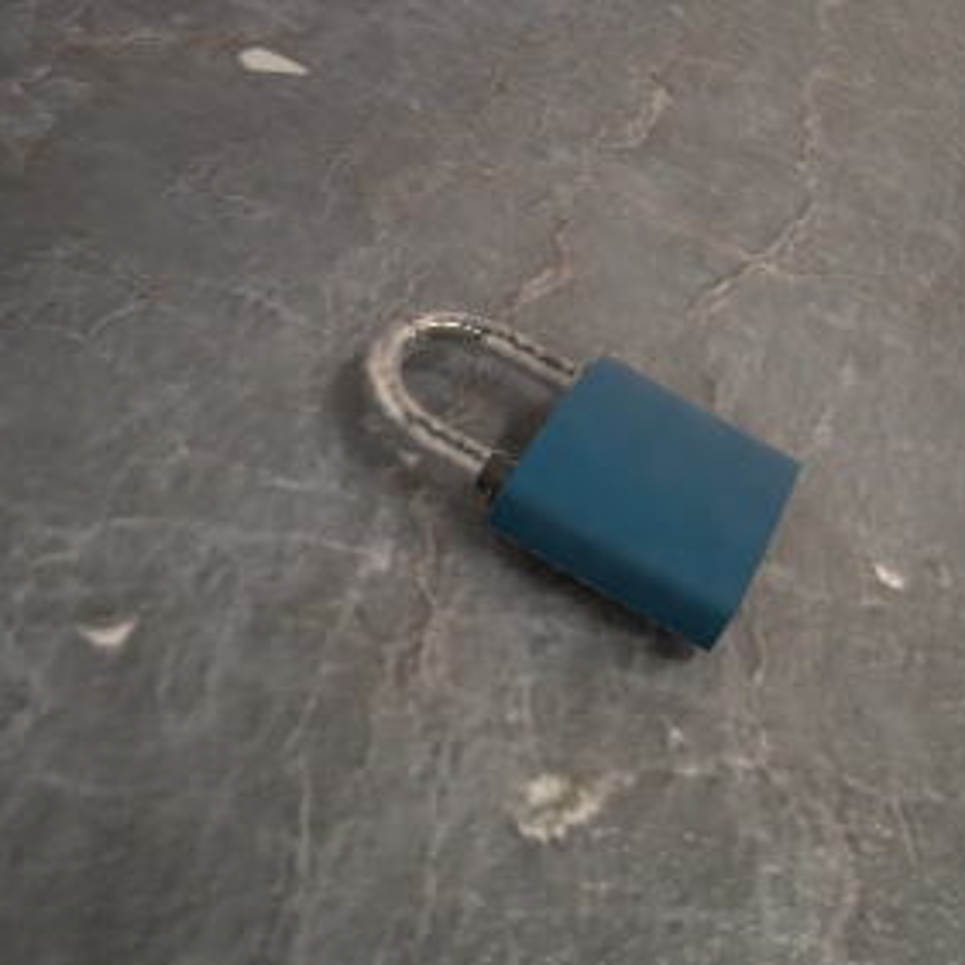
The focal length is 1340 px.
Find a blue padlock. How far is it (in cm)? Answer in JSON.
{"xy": [592, 472], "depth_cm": 17.6}
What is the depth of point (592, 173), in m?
0.266
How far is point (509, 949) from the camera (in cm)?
13.9
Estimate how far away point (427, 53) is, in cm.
27.7
